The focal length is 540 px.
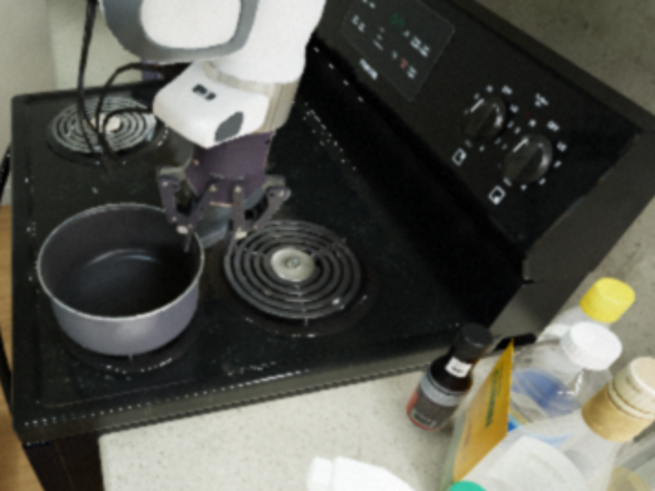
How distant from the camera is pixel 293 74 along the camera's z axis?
0.46m

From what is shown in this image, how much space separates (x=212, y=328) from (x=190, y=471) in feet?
0.58

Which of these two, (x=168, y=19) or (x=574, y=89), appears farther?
(x=574, y=89)

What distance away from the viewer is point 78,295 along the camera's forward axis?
0.63m

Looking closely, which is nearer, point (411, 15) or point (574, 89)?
point (574, 89)

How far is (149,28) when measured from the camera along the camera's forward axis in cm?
36.5

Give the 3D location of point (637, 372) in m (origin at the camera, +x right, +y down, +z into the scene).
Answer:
(0.192, 0.087, 0.420)

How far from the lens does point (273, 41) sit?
1.397ft

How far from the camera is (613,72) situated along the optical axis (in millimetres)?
701

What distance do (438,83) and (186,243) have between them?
14.83 inches

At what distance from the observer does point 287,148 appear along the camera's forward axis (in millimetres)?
990

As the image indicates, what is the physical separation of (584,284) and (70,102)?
907 millimetres

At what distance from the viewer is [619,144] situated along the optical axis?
56.7cm

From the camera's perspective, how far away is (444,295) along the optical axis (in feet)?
2.55

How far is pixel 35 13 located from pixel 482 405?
1779mm

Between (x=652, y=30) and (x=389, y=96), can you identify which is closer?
(x=652, y=30)

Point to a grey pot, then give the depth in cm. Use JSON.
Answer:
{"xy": [100, 263], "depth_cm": 67.8}

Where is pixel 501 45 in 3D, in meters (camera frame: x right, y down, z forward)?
(0.171, -0.214, 0.675)
